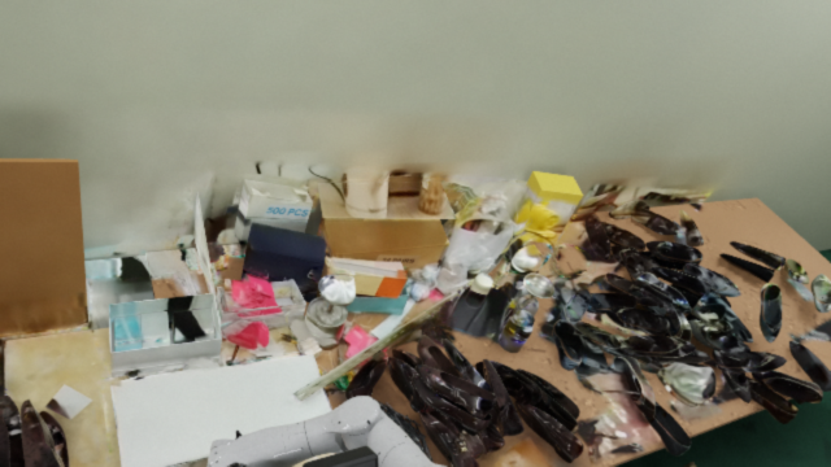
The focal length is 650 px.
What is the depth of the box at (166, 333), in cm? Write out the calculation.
Physical size ~ 31.7 cm
Opposite edges: (110, 340), (220, 328)
Size in pixels = sqrt((220 - 110)**2 + (340 - 328)**2) = 111 px
Distance from the camera = focal length * physical size / size in pixels = 650 * 31.7 / 111 = 185.6 cm
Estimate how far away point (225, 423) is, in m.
1.746
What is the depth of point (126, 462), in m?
1.592
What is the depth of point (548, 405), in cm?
211.8
